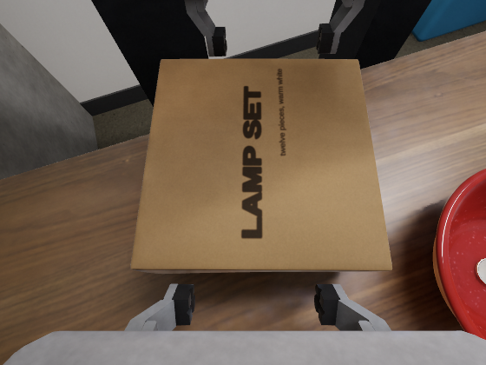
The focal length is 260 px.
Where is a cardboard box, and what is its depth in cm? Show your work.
Pixel: (305, 154)
Edges: (144, 166), (376, 166)
Apparent span = 376 - 144 = 232 px
Real span ≈ 14.9 cm
Depth = focal length * real span / apparent span = 260 * 14.9 / 232 = 16.7 cm
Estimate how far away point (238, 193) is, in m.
0.161
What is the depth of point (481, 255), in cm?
22.8
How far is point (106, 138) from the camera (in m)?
1.269
